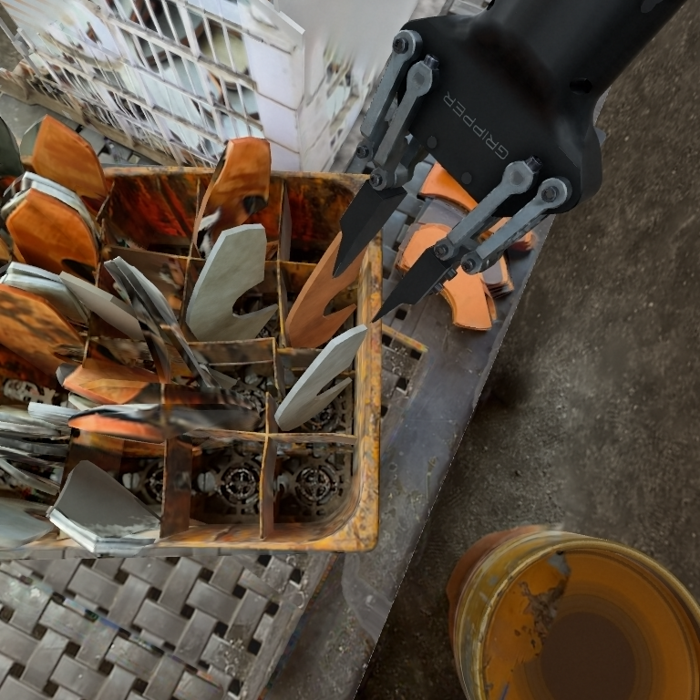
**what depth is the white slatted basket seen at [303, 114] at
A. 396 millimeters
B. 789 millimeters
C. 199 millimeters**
A

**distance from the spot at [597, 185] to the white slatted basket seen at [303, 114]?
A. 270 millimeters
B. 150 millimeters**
A

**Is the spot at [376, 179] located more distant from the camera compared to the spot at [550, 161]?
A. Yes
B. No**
A

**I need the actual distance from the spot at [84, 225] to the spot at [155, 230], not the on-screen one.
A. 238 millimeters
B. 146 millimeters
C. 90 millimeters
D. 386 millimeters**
B

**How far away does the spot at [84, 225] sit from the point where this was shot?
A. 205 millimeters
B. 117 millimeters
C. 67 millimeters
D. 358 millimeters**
D

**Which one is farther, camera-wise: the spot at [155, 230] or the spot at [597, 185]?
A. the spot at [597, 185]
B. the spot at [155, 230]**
B

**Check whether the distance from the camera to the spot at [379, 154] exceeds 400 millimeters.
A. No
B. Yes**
A

